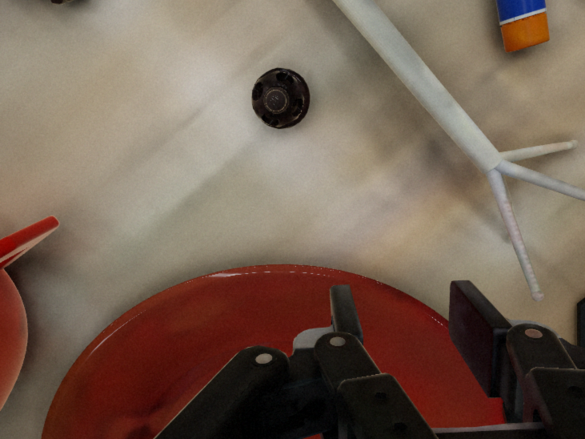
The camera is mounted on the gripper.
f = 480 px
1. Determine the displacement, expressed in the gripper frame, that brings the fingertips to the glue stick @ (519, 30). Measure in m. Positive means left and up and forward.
(-0.064, 0.098, 0.074)
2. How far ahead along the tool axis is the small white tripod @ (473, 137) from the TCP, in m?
0.055
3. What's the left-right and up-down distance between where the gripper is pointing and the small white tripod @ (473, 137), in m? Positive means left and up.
(-0.040, 0.053)
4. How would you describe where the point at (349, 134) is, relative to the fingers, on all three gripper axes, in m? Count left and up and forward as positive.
(0.010, 0.051, 0.090)
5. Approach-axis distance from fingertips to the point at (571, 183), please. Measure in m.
0.092
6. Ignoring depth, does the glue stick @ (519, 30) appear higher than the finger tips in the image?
yes
